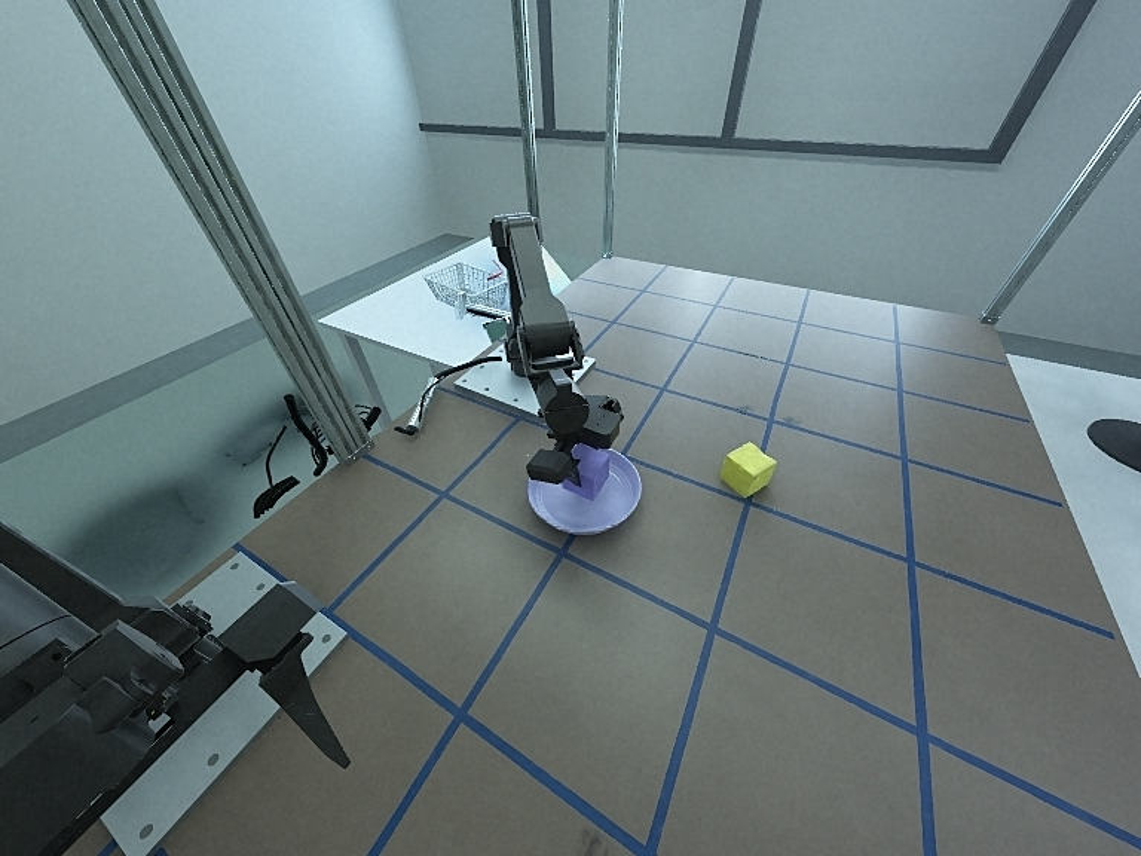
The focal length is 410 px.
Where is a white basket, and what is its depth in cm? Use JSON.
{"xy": [450, 302], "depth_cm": 146.5}
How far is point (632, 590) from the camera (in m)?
0.598
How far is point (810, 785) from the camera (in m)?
0.436
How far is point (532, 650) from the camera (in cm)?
54.2
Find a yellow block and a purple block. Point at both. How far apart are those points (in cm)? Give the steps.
Yellow block: pixel (740, 468), depth ≈ 69.6 cm
Purple block: pixel (599, 465), depth ≈ 65.3 cm
Offset in the image plane ≈ 24.4 cm
Depth offset = 69.6 - 65.3 = 4.3 cm
Distance = sqrt(offset in the image plane^2 + depth offset^2) = sqrt(24.4^2 + 4.3^2) = 24.8 cm
